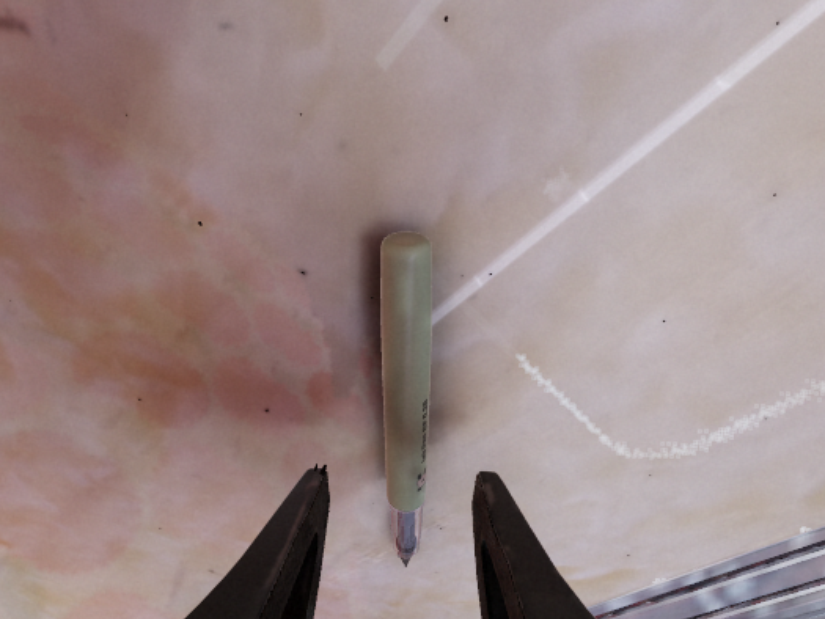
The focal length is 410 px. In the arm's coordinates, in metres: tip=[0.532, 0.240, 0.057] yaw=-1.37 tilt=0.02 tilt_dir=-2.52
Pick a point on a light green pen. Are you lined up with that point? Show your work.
Light green pen: pixel (406, 475)
Where the gripper would land: (401, 459)
Offset right in the image ~ 0.001 m
Offset up in the image ~ -0.006 m
Image right, in the arm's axes = (cos(yaw), sin(yaw)) = (cos(-1.37), sin(-1.37)) = (0.199, -0.980)
Image up, in the arm's axes = (-sin(yaw), cos(yaw)) = (0.980, 0.199)
Move = offset right * image right + offset up * image up = 0.001 * (0.199, -0.980) + (-0.006) * (0.980, 0.199) = (-0.006, -0.002) m
Goal = tip + move = (0.532, 0.240) + (-0.006, -0.002) = (0.526, 0.238) m
Length of the move = sqrt((-0.006)**2 + (-0.002)**2) = 0.006 m
Lined up (within 0.02 m)? 0.006 < 0.02, so yes
